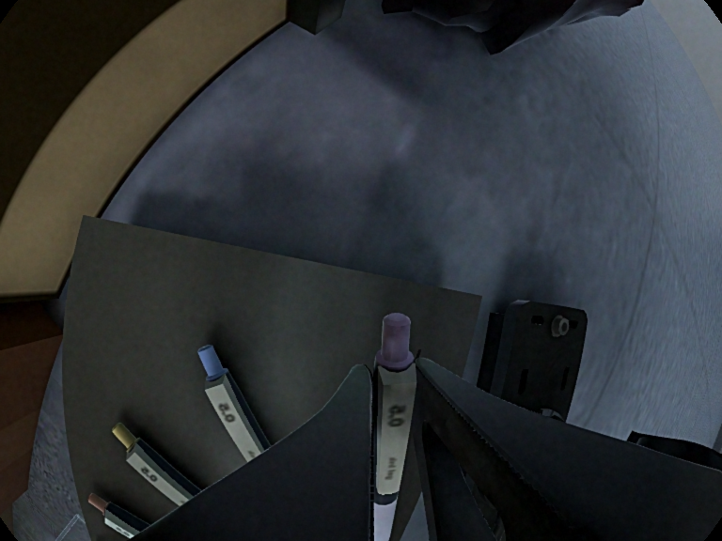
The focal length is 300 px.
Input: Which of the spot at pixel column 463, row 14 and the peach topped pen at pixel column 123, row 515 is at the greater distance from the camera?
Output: the spot at pixel column 463, row 14
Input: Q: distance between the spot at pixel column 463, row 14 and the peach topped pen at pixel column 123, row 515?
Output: 13.1 inches
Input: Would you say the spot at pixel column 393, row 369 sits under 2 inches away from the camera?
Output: nope
